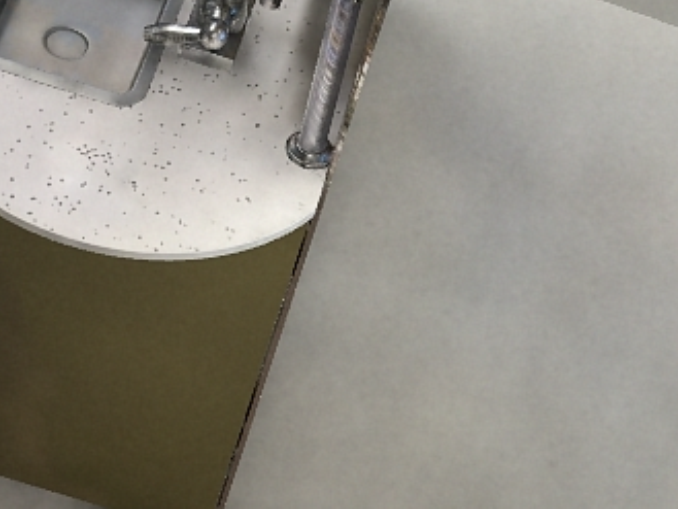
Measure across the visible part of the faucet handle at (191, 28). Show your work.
Physical size: about 7.8 cm
Edges: (144, 28), (230, 28)
Apparent size = 230 - 144 = 86 px
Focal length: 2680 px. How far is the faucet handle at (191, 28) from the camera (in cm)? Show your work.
Distance from the camera = focal length * physical size / apparent size = 2680 * 7.8 / 86 = 243.1 cm
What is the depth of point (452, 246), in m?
3.133
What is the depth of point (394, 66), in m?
3.317
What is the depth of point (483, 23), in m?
3.416
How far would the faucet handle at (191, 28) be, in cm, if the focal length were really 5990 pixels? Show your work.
Distance from the camera = focal length * physical size / apparent size = 5990 * 7.8 / 86 = 543.3 cm
